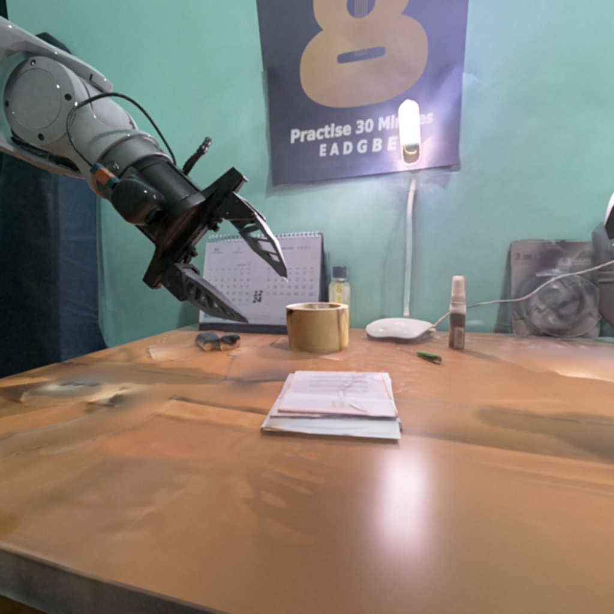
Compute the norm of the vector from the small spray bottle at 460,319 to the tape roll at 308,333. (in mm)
224
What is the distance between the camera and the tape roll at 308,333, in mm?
493
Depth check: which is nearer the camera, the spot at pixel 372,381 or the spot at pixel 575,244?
spot at pixel 372,381
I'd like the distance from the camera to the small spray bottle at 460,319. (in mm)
494
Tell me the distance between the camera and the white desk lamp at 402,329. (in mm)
544
